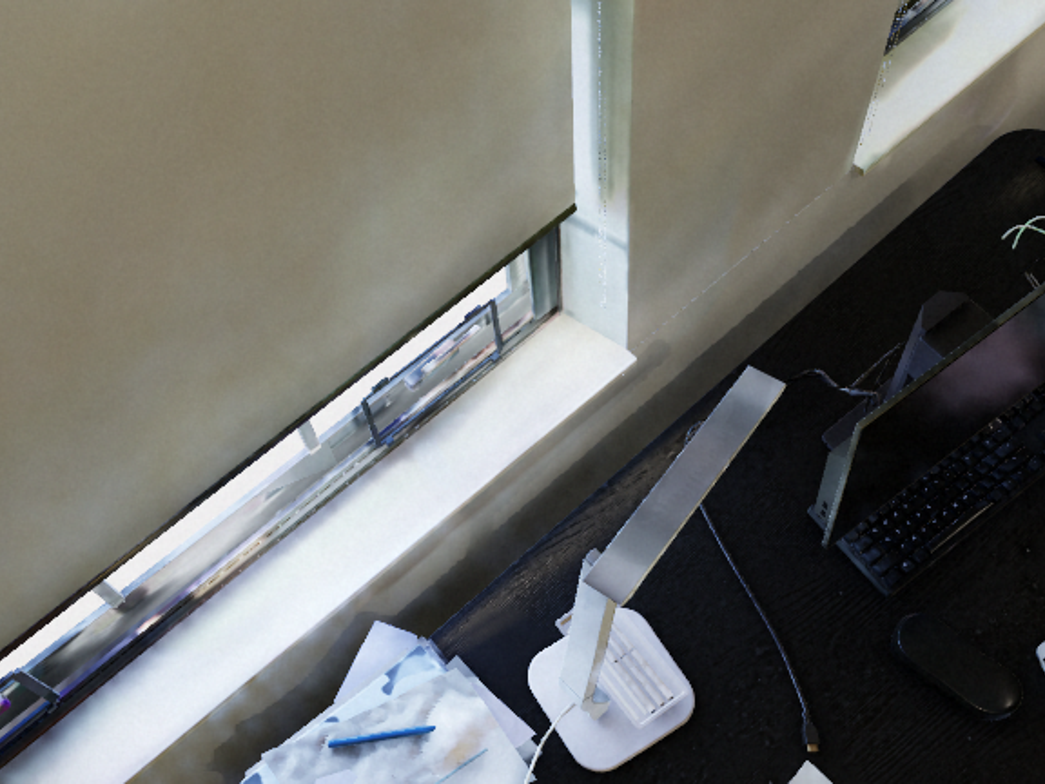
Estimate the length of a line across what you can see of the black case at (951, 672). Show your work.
Real span ≈ 7.3 cm
Endpoints: (937, 693), (971, 646)
Apparent span = sqrt((971 - 937)^2 + (693 - 646)^2) = 58 px
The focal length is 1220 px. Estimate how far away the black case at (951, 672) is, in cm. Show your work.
Depth = focal length * real span / apparent span = 1220 * 7.3 / 58 = 153.6 cm
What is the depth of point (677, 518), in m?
1.32
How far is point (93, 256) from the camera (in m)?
1.04
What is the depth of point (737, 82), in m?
1.47
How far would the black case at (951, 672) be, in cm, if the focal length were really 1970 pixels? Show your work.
Depth = focal length * real span / apparent span = 1970 * 7.3 / 58 = 247.9 cm
